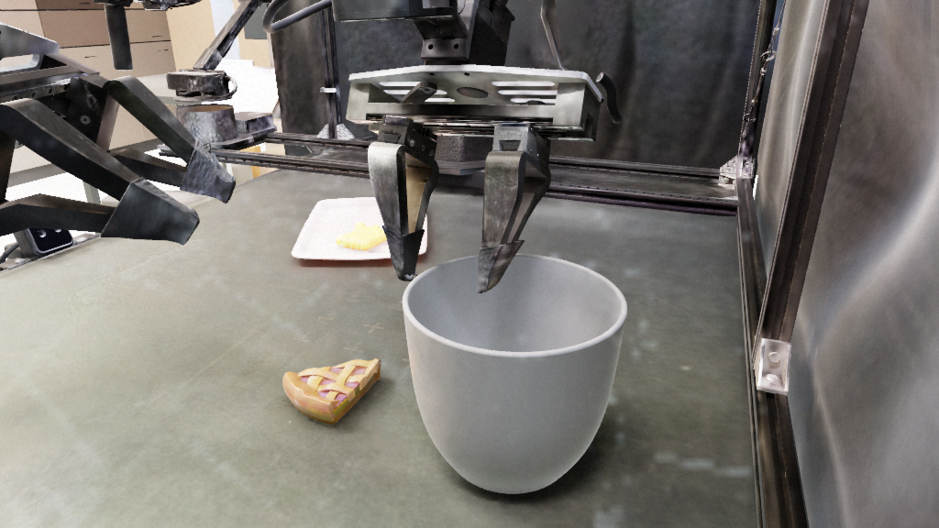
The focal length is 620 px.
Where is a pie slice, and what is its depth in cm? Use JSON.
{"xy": [345, 385], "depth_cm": 43.4}
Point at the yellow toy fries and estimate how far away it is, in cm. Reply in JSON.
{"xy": [359, 238], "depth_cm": 70.5}
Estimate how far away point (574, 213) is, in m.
0.84
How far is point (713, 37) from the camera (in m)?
0.93
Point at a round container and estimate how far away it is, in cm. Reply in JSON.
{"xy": [537, 360], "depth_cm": 29.3}
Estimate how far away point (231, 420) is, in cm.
42.2
